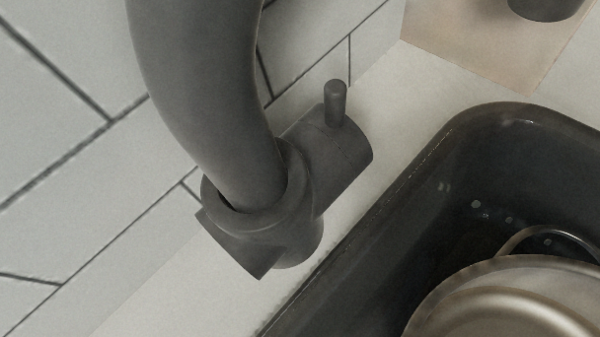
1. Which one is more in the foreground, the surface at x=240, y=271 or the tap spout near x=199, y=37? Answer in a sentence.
Comparing the surface at x=240, y=271 and the tap spout near x=199, y=37, the smaller distance from the camera belongs to the tap spout near x=199, y=37.
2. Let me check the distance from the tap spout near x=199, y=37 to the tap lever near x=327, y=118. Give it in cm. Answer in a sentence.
Going straight from the tap spout near x=199, y=37 to the tap lever near x=327, y=118 covers 6.7cm.
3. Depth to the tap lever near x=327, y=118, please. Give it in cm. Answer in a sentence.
The depth of the tap lever near x=327, y=118 is 10.7cm.
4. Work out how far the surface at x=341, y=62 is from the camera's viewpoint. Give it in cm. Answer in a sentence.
Relative to the camera, the surface at x=341, y=62 sits at a depth of 15.3cm.
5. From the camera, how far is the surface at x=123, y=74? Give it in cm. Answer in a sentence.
The distance from the camera to the surface at x=123, y=74 is 8.1cm.
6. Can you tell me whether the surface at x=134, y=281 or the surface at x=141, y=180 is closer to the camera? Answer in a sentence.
When the surface at x=134, y=281 and the surface at x=141, y=180 are compared by distance to the camera, the closer is the surface at x=141, y=180.
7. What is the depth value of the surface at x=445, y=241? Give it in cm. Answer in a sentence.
The camera depth at the surface at x=445, y=241 is 18.1cm.
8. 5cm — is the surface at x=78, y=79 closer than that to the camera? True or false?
False
